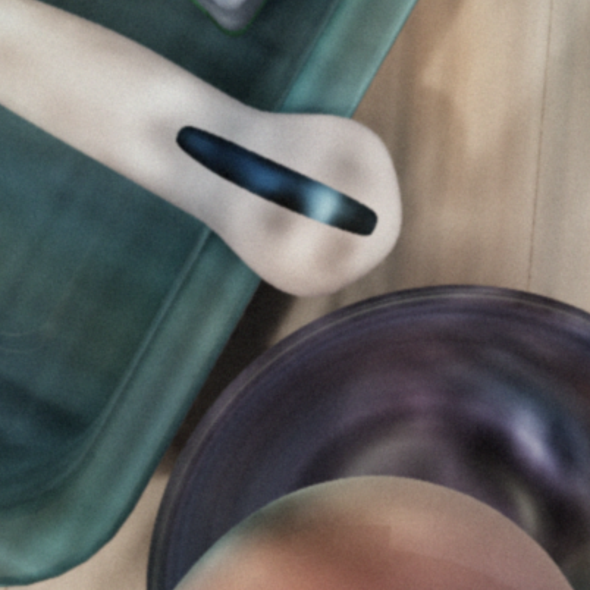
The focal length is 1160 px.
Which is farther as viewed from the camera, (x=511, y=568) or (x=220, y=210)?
(x=220, y=210)

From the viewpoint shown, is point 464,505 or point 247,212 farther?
point 247,212

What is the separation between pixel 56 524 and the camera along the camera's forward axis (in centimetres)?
27.7

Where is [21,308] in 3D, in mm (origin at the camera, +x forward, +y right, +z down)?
(341, -78, 4)

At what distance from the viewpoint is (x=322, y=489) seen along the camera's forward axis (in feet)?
0.627

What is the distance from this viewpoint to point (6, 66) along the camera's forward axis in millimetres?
275

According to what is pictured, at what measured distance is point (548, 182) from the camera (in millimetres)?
349

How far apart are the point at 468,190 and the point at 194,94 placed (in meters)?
0.110

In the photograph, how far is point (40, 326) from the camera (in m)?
0.341

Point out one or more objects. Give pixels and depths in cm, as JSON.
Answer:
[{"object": "white brush", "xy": [235, 163], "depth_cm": 26.4}]

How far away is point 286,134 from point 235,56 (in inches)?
3.57

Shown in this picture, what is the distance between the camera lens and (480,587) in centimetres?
16.7

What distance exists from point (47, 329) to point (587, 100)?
174mm

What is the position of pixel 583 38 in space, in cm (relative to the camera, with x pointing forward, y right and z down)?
(35.1, 8.7, -7.7)

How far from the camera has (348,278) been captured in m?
0.263

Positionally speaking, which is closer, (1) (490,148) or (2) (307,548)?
(2) (307,548)

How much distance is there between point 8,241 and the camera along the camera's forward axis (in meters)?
0.342

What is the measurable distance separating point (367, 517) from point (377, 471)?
0.528 ft
